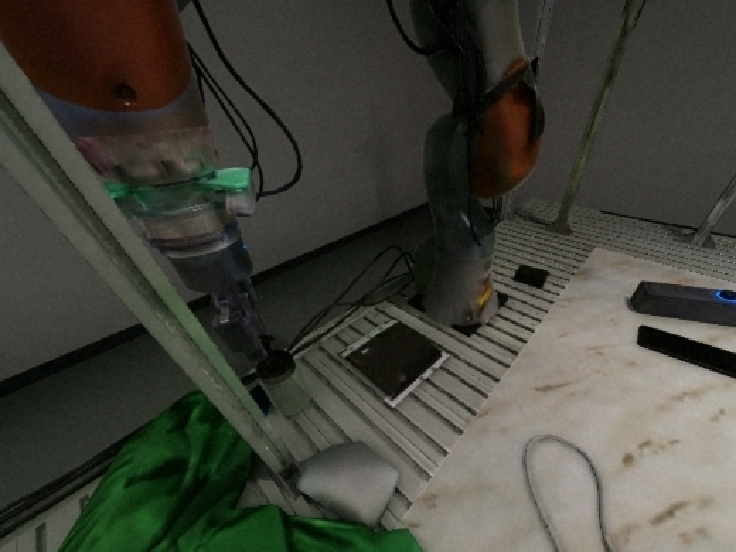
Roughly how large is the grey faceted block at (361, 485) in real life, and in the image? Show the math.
Physical span ≈ 13.4 cm
Edge pixels: (314, 454), (389, 504)
Span in the image = √((389 − 314)² + (504 − 454)²) = 90 px
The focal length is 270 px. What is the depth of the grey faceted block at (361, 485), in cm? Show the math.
Distance = focal length × physical span / span in the image = 270 × 13.4 / 90 = 40.2 cm
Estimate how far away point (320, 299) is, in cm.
202.5
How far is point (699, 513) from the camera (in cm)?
35.8
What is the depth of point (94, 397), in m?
1.427
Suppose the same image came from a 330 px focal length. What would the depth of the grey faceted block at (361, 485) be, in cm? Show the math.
Distance = focal length × physical span / span in the image = 330 × 13.4 / 90 = 49.1 cm
